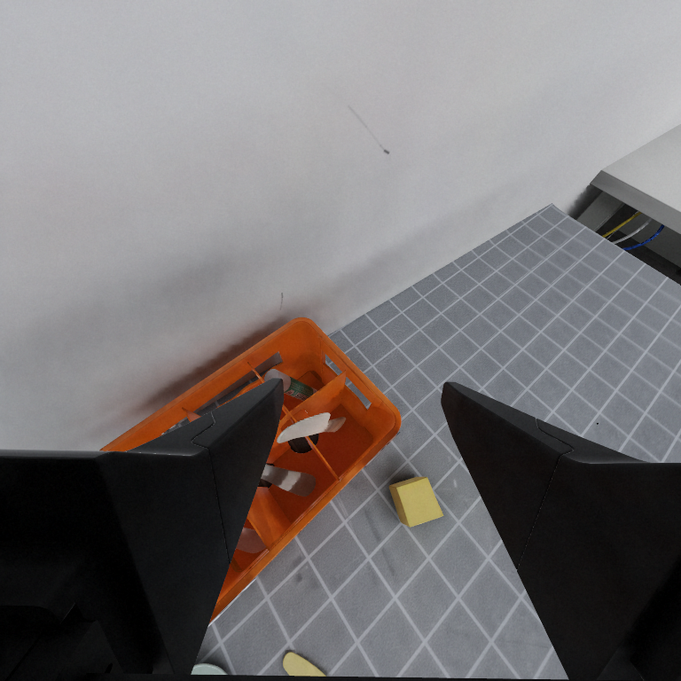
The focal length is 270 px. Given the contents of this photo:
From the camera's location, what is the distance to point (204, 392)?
0.223 metres

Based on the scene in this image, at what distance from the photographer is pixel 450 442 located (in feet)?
1.059

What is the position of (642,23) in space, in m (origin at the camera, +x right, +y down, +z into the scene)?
(0.305, -0.320, 0.268)

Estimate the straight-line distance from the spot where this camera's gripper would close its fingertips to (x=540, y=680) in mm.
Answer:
80

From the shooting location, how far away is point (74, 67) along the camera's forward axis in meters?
0.093

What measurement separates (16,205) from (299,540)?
32.3 cm

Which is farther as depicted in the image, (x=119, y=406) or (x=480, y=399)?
(x=119, y=406)

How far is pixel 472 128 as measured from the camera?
0.774 ft

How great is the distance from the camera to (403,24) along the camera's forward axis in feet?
0.469

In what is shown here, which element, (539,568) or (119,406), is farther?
(119,406)

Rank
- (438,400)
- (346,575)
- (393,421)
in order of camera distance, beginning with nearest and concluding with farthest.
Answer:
(393,421)
(346,575)
(438,400)

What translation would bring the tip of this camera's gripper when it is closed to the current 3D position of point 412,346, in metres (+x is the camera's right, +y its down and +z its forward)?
(0.095, -0.013, 0.275)

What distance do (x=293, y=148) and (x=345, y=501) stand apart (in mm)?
322

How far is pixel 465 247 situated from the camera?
0.445m

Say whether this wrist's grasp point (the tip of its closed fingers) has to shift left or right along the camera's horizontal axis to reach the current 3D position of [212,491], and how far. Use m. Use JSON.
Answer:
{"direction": "left", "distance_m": 0.037}

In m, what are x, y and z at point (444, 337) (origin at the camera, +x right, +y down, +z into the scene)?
(0.154, -0.005, 0.392)

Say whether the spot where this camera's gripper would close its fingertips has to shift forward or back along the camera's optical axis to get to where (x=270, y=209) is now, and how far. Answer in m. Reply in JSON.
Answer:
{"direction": "forward", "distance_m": 0.071}

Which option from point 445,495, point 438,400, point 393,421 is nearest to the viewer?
point 393,421

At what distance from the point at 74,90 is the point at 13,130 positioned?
26 mm

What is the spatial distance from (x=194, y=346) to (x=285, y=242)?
0.123m

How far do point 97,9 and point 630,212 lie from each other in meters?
1.534

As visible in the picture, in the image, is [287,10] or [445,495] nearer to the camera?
[287,10]

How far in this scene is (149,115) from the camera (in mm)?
113

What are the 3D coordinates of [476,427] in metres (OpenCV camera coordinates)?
(0.043, 0.027, 0.084)

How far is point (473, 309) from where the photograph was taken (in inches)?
16.45

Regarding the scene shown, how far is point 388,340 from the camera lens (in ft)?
1.270

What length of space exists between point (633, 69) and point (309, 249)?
18.71 inches
